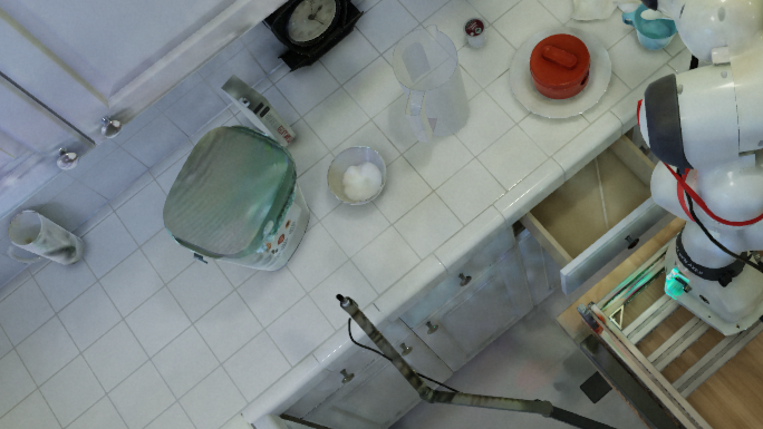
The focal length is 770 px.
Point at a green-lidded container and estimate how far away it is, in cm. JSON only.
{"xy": [243, 222], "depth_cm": 139.3}
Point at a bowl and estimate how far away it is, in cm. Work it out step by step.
Location: (356, 178)
Edge pixels: (356, 145), (356, 205)
Size in pixels = 205 - 145 = 60 px
Actual size ≈ 12.1 cm
Distance from the camera = focal length × actual size / size in pixels = 770 × 12.1 / 60 = 155.3 cm
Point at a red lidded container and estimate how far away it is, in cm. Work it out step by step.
Location: (563, 76)
Edge pixels: (559, 33), (559, 98)
Size in pixels = 98 - 33 = 65 px
Actual size ≈ 13.0 cm
Distance from the camera = focal length × actual size / size in pixels = 770 × 13.0 / 65 = 154.0 cm
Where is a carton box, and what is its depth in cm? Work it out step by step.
Location: (261, 113)
Edge pixels: (229, 79), (289, 143)
Size in pixels = √((289 - 229)² + (143 - 79)²) = 88 px
Actual size ≈ 18.5 cm
Distance from the camera = focal length × actual size / size in pixels = 770 × 18.5 / 88 = 161.9 cm
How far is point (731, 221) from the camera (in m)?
0.998
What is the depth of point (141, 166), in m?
1.686
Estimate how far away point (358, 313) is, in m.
1.411
